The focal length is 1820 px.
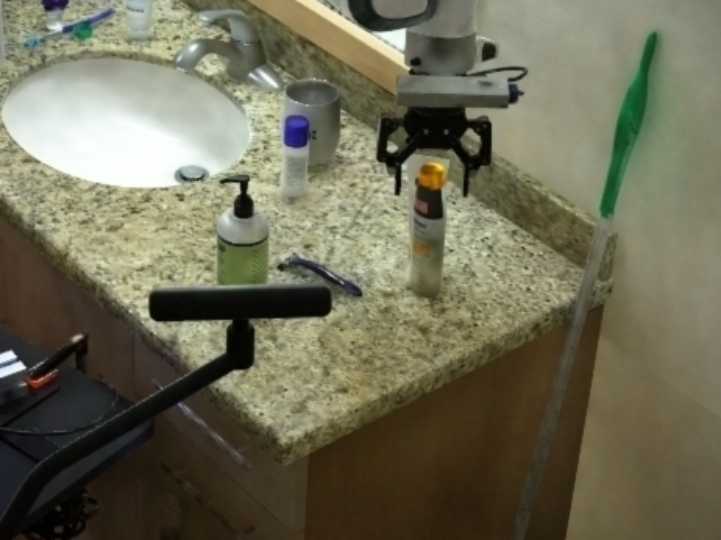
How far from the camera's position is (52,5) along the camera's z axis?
294.1 cm

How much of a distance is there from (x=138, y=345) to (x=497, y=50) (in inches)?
24.46

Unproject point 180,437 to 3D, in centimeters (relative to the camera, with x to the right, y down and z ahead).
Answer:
(-24.2, 22.5, 244.6)

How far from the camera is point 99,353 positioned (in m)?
2.553

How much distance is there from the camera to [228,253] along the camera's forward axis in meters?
2.331

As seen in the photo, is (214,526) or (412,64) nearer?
(412,64)

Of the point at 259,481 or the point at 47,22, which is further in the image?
the point at 47,22

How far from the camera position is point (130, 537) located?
2.687 m

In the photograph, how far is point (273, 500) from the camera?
2301mm

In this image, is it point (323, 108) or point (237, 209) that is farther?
point (323, 108)

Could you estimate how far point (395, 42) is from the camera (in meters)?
2.664

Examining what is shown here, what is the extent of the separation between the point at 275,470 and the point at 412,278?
328mm

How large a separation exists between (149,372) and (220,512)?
21.8 centimetres

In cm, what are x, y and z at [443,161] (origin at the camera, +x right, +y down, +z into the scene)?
(11.0, -14.3, 239.3)

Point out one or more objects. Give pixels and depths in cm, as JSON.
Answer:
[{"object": "sunscreen bottle", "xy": [422, 225], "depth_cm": 235.0}, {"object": "purple bathroom utensil", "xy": [317, 267], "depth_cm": 242.6}, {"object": "silver faucet", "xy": [250, 61], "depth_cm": 283.9}, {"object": "green soap pump bottle", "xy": [236, 234], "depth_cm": 231.2}]

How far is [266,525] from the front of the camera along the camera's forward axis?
7.678ft

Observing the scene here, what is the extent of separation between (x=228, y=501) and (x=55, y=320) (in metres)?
0.421

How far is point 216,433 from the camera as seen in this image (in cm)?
230.3
